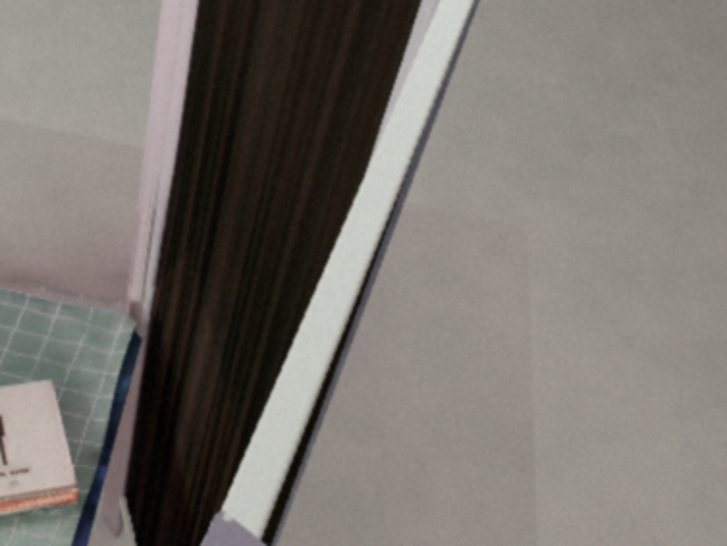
Operator: Do you think the spot at pixel (143,355) or the spot at pixel (313,60) is closer to the camera?
Robot: The spot at pixel (313,60).
Operator: How far is the spot at pixel (255,494) from me, looking through this camera?
Robot: 35.6 cm.
Operator: The spot at pixel (232,475) — depth?
Robot: 138.4 cm.
Operator: Tell me the distance between the spot at pixel (313,60) and the spot at pixel (263,317).
Robot: 30.8 cm.
Operator: How far off is the spot at pixel (296,261) from the spot at pixel (143,355)?
Robot: 76.6 cm.
